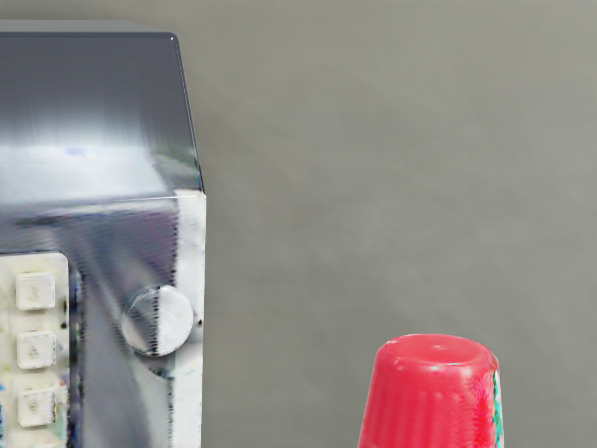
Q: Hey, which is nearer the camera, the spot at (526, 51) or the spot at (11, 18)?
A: the spot at (11, 18)
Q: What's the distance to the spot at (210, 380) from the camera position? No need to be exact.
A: roughly 20 inches
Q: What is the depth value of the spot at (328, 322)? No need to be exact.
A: roughly 21 inches
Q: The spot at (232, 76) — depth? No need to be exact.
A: roughly 19 inches
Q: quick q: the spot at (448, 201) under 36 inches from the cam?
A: yes
